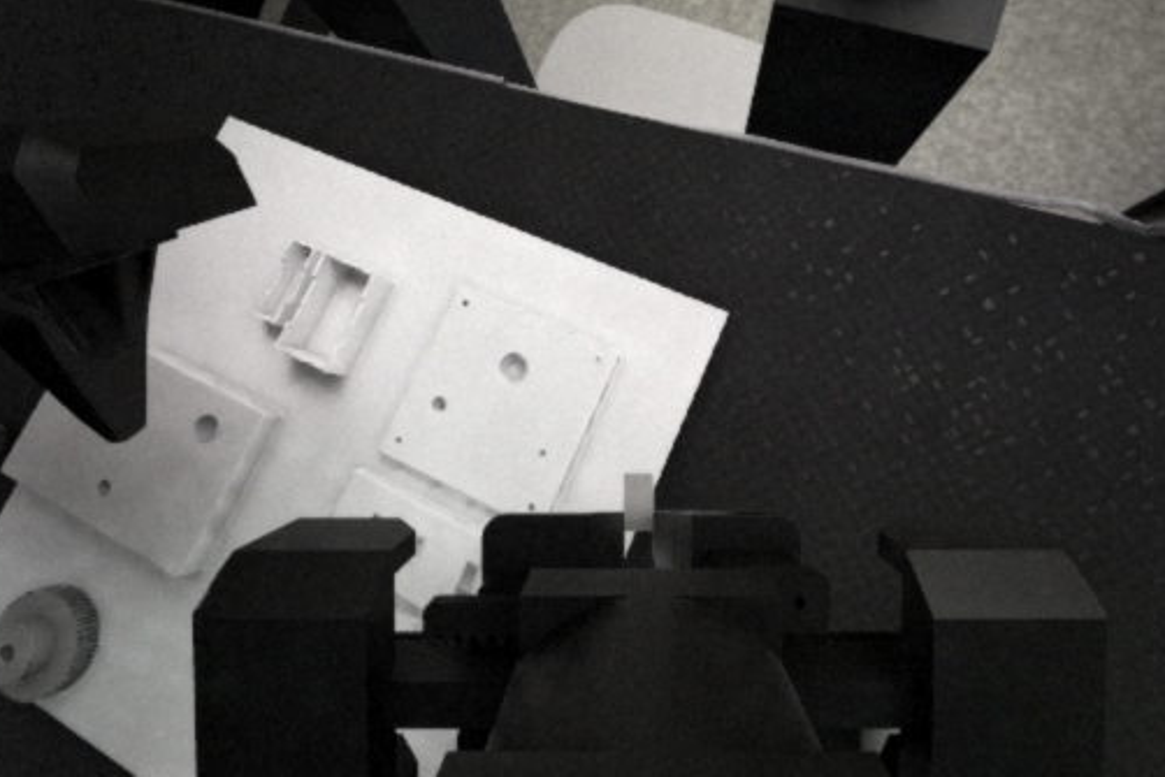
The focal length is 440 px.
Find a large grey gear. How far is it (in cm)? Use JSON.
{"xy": [35, 641], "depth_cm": 25.4}
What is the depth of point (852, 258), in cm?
26.5
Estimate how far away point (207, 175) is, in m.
0.13
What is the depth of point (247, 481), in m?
0.27
